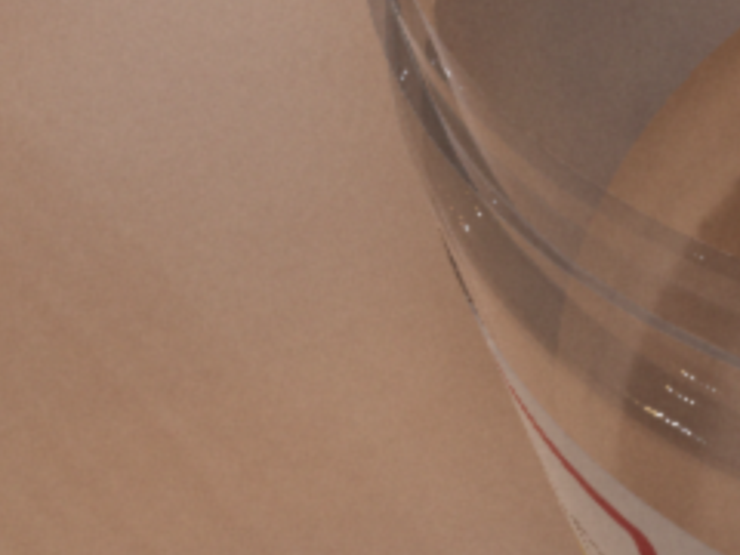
nearer of the spot at (x=32, y=94) and the spot at (x=266, y=303) = spot at (x=266, y=303)
far object the spot at (x=285, y=331) vs the spot at (x=248, y=47) = spot at (x=248, y=47)
distance from camera to the spot at (x=94, y=171) (centimetres) = 20.1
distance the spot at (x=32, y=94) to the spot at (x=266, y=303) (centimetres) = 4.8
the spot at (x=275, y=23) to the spot at (x=285, y=331) straight line (centimetres) = 4.4
camera depth of the spot at (x=275, y=23) (centimetres) = 20.7
the spot at (x=164, y=291) camera range (centimetres) = 18.6
distance between the spot at (x=248, y=47) and the spot at (x=164, y=291) (centimetres) = 3.4
